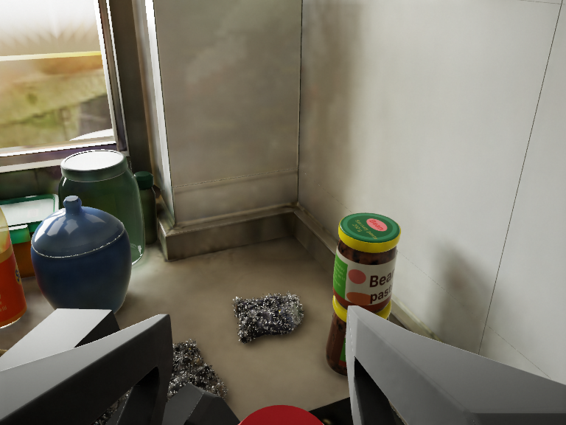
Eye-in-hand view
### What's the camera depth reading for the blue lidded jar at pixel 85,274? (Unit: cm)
Approx. 60.8 centimeters.

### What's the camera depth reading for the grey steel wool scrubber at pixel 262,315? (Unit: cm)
Approx. 65.5 centimeters.

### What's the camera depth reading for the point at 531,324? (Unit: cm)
Approx. 44.0 centimeters.

